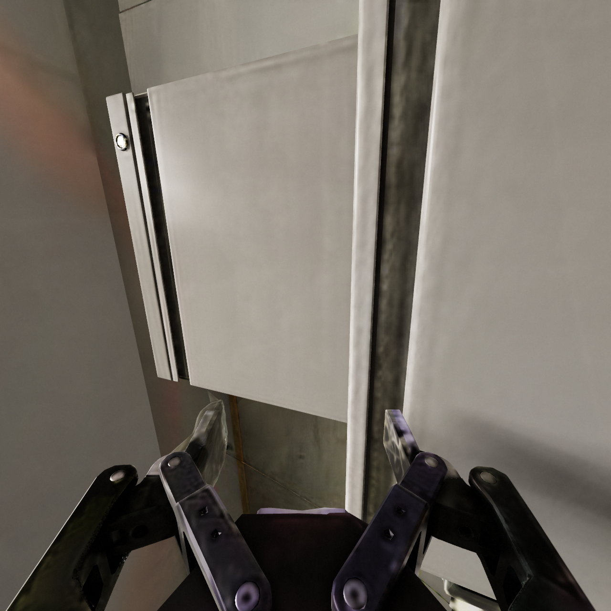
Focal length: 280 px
Q: remaining gripper advance to the point at [332, 110]? [centimetres]
A: Approx. 14.5 cm
Q: State the gripper-frame displacement from the fingertips to the point at [294, 150]. [centimetres]
A: Left by 1.0 cm; up by 17.0 cm; forward by 15.9 cm
Q: How far must the end effector move forward until its tips are level with the point at [284, 67]? [centimetres]
A: Approx. 16.2 cm
Q: Does the end effector need a leftward or rightward shift to align with the point at [332, 110]?
A: Right
